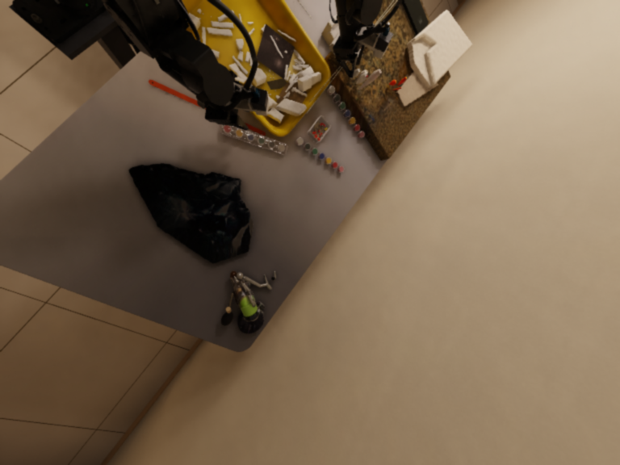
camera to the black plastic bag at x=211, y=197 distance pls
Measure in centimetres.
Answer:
Roughly 54.5 centimetres.
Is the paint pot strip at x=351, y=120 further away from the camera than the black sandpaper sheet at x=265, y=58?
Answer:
Yes
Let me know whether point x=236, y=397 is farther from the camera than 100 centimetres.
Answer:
No
